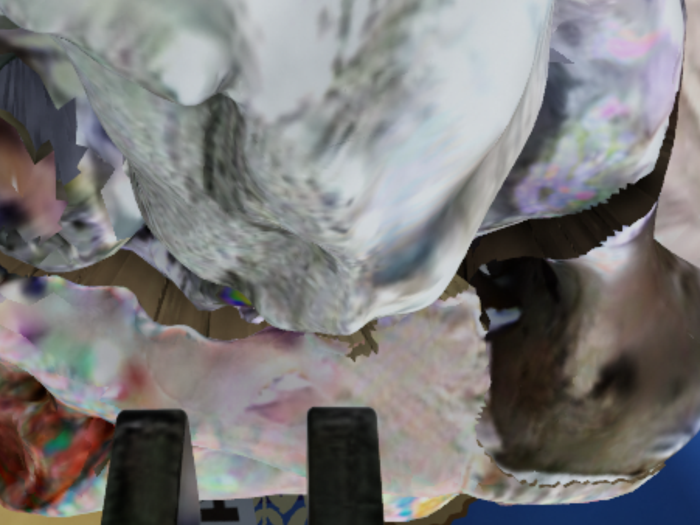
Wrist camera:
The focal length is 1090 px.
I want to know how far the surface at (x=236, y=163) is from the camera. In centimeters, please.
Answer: 14.1 cm
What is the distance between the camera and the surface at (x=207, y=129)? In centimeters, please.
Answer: 14.4 cm
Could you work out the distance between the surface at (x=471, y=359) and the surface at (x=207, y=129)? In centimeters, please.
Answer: 11.7 cm
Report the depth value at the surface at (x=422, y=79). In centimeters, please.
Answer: 13.7 cm
